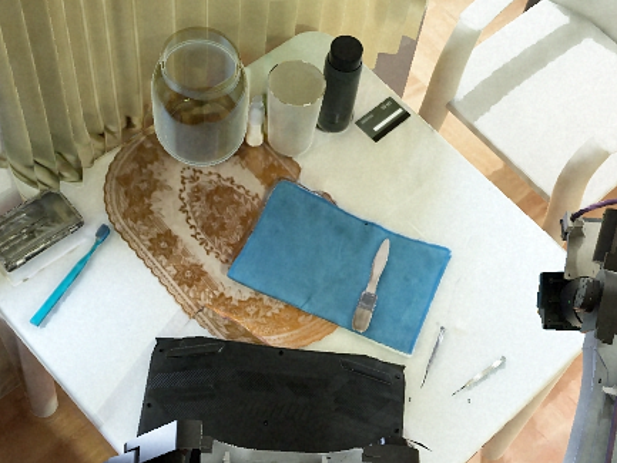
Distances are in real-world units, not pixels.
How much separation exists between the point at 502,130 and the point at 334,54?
62.5 cm

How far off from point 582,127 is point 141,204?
37.90 inches

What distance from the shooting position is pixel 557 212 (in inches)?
77.72

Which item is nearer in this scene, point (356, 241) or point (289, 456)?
point (289, 456)

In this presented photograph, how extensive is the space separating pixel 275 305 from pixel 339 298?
96mm

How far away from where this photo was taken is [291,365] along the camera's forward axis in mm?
1474

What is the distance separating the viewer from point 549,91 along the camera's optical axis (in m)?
2.120

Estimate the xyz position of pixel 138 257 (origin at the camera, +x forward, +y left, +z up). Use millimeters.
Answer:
(1562, 251, -38)

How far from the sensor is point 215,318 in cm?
152.4

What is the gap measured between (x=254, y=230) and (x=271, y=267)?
68 millimetres

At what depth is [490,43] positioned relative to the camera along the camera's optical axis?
216.6 cm

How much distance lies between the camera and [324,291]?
1555 mm

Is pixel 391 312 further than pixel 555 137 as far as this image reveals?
No

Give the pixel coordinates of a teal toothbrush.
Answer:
[61, 285]

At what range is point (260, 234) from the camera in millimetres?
1591

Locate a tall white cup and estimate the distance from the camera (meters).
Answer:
(285, 106), 1.544 meters

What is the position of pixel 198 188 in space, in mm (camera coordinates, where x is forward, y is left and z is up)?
(1628, 170, 67)

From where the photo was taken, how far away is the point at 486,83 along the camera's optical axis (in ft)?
6.933

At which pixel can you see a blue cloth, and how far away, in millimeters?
(309,238), 1596 millimeters

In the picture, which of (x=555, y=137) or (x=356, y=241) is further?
(x=555, y=137)

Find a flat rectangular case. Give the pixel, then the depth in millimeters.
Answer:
(12, 245), 1535 millimeters

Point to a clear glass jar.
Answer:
(211, 113)
